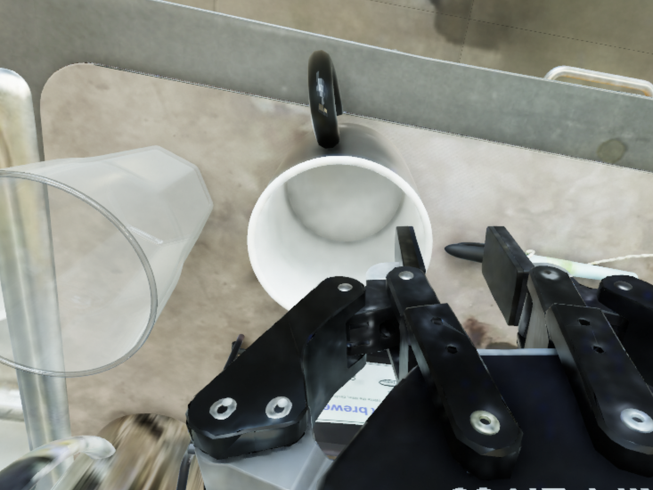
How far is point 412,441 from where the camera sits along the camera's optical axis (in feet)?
0.248

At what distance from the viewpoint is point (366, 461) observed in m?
0.073

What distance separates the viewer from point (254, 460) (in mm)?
79

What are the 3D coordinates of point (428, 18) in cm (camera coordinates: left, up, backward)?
(-24.7, 54.9, -97.2)

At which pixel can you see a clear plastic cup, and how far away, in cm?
(44, 305), 22.5 cm

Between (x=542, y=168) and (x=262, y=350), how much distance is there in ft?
0.777

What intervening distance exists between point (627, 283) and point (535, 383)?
52 mm

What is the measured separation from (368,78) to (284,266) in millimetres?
125

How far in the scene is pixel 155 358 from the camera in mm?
342

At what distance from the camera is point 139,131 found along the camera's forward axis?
0.269 m

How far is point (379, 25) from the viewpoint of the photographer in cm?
98.8

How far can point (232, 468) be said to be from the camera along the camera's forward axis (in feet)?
0.259

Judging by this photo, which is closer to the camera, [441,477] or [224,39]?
[441,477]

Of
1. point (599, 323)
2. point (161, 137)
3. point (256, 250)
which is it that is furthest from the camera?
point (161, 137)

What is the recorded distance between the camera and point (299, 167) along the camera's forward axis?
6.70 inches

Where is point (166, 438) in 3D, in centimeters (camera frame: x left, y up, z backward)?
(12.2, -14.9, -34.2)

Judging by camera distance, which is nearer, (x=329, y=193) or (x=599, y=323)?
(x=599, y=323)

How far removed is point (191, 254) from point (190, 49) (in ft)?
0.436
